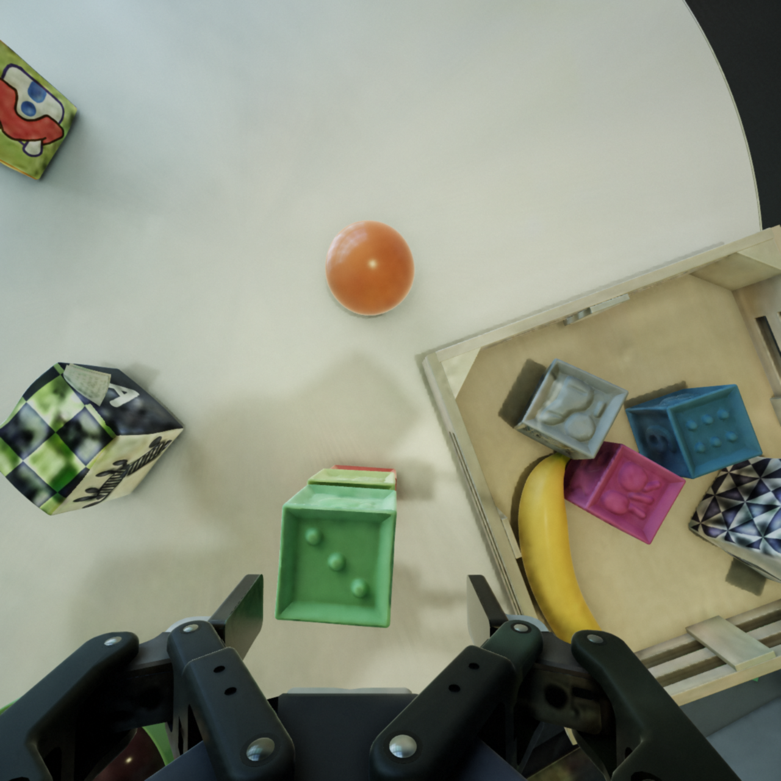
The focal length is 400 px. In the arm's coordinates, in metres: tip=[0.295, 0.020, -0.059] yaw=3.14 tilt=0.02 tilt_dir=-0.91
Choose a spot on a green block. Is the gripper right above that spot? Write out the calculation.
Green block: at (320, 557)
Spot straight below the gripper: (369, 567)
Gap right in the image ~ -0.023 m
Gap up in the image ~ 0.004 m
Image right, in the arm's axes = (cos(yaw), sin(yaw)) = (cos(3.14), sin(3.14)) = (-1.000, 0.002)
Image up, in the arm's axes = (-sin(yaw), cos(yaw)) = (-0.002, -1.000)
Move = gap right * image right + gap up * image up = -0.023 * (-1.000, 0.002) + 0.004 * (-0.002, -1.000) = (0.023, -0.004) m
New position = tip + move = (0.295, 0.020) + (0.023, -0.004) = (0.318, 0.016) m
Distance to move = sqrt(0.023**2 + (-0.004)**2) = 0.023 m
Lined up (within 0.02 m)? 0.023 >= 0.02, so no
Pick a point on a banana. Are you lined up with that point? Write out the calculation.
Banana: at (567, 616)
Spot straight below the gripper: (369, 567)
Gap right in the image ~ 0.141 m
Gap up in the image ~ -0.083 m
Image right, in the arm's axes = (cos(yaw), sin(yaw)) = (cos(3.14), sin(3.14)) = (-1.000, 0.002)
Image up, in the arm's axes = (-sin(yaw), cos(yaw)) = (-0.002, -1.000)
Move = gap right * image right + gap up * image up = 0.141 * (-1.000, 0.002) + (-0.083) * (-0.002, -1.000) = (-0.141, 0.083) m
New position = tip + move = (0.295, 0.020) + (-0.141, 0.083) = (0.154, 0.103) m
Distance to move = sqrt((-0.141)**2 + 0.083**2) = 0.164 m
Lined up (within 0.02 m)? 0.164 >= 0.02, so no
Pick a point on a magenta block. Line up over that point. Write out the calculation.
Magenta block: at (615, 490)
Spot straight below the gripper: (369, 567)
Gap right in the image ~ 0.173 m
Gap up in the image ~ 0.014 m
Image right, in the arm's axes = (cos(yaw), sin(yaw)) = (cos(3.14), sin(3.14)) = (-1.000, 0.002)
Image up, in the arm's axes = (-sin(yaw), cos(yaw)) = (-0.002, -1.000)
Move = gap right * image right + gap up * image up = 0.173 * (-1.000, 0.002) + 0.014 * (-0.002, -1.000) = (-0.173, -0.014) m
New position = tip + move = (0.295, 0.020) + (-0.173, -0.014) = (0.122, 0.006) m
Distance to move = sqrt((-0.173)**2 + (-0.014)**2) = 0.174 m
Lined up to begin with (within 0.02 m)? 0.174 >= 0.02, so no
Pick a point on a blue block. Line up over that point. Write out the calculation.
Blue block: at (713, 432)
Spot straight below the gripper: (369, 567)
Gap right in the image ~ 0.245 m
Gap up in the image ~ 0.055 m
Image right, in the arm's axes = (cos(yaw), sin(yaw)) = (cos(3.14), sin(3.14)) = (-1.000, 0.002)
Image up, in the arm's axes = (-sin(yaw), cos(yaw)) = (-0.002, -1.000)
Move = gap right * image right + gap up * image up = 0.245 * (-1.000, 0.002) + 0.055 * (-0.002, -1.000) = (-0.245, -0.055) m
New position = tip + move = (0.295, 0.020) + (-0.245, -0.055) = (0.050, -0.035) m
Distance to move = sqrt((-0.245)**2 + (-0.055)**2) = 0.251 m
Lined up to begin with (within 0.02 m)? 0.251 >= 0.02, so no
